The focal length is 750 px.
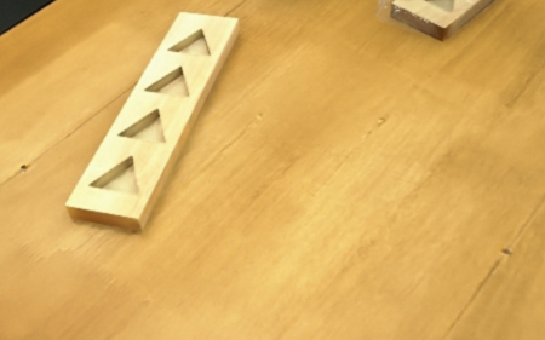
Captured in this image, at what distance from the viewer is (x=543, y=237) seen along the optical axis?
18.18 inches

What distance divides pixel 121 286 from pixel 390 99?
23.7 centimetres

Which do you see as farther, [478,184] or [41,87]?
[41,87]

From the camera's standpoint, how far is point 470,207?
0.482 m

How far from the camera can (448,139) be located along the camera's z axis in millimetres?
523

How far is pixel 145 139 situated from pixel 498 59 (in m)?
0.274

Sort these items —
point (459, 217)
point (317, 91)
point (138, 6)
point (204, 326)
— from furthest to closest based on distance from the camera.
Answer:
point (138, 6) > point (317, 91) > point (459, 217) > point (204, 326)

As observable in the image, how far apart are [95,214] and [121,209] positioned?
0.019 m

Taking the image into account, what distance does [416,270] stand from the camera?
1.486ft

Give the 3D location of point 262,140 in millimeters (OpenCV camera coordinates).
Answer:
(-7, -21, 536)

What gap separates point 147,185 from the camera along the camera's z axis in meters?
0.497

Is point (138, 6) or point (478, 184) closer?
point (478, 184)

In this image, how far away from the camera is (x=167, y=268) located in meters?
0.468

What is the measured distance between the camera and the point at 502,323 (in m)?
0.425

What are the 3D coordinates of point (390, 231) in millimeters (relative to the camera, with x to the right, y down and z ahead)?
(74, 39, 474)

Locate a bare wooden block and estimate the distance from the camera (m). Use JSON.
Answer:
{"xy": [131, 147], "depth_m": 0.522}

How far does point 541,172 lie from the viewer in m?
0.497

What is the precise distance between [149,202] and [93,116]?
111mm
